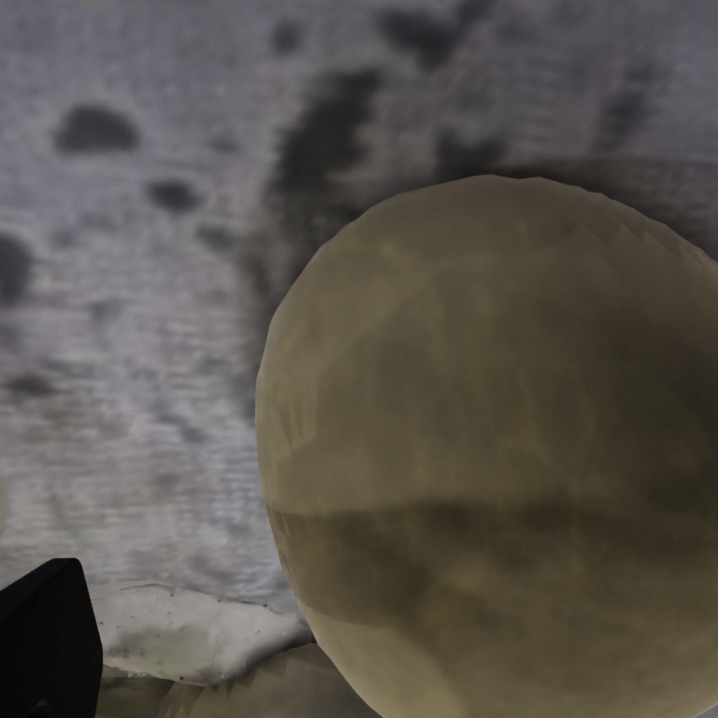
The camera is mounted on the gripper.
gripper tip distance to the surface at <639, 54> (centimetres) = 5.5
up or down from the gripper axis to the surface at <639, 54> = up
